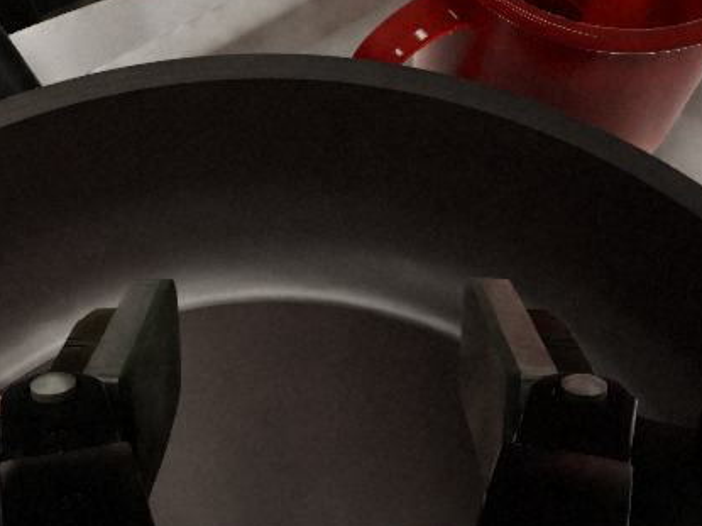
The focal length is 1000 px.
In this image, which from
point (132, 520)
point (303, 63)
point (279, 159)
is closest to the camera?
point (132, 520)

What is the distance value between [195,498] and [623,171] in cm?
13.0

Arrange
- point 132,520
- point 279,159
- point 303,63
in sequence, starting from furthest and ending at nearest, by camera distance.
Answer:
point 279,159 > point 303,63 > point 132,520

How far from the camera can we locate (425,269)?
26.9 cm

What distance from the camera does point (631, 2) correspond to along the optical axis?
26.5cm

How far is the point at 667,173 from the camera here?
0.23 meters

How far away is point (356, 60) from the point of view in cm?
23.9

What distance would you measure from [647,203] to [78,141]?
13.7 centimetres

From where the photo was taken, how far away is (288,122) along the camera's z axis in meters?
0.25

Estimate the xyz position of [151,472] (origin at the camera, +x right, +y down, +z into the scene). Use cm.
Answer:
(-2.8, 2.9, 13.7)

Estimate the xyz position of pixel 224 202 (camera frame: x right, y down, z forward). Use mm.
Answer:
(-34, -16, 266)

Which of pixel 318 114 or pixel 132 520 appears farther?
pixel 318 114

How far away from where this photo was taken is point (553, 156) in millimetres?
236

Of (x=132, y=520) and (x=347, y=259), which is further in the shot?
(x=347, y=259)

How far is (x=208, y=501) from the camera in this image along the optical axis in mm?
249

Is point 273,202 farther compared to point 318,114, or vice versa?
point 273,202

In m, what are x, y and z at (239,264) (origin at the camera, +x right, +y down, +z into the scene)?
(-0.031, 0.000, 0.271)

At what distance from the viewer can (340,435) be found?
0.26m

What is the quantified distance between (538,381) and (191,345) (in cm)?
15.8

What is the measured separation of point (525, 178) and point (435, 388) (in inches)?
2.35

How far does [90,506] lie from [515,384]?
59 millimetres

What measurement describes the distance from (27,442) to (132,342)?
3.1 cm

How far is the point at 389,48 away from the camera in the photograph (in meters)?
0.24
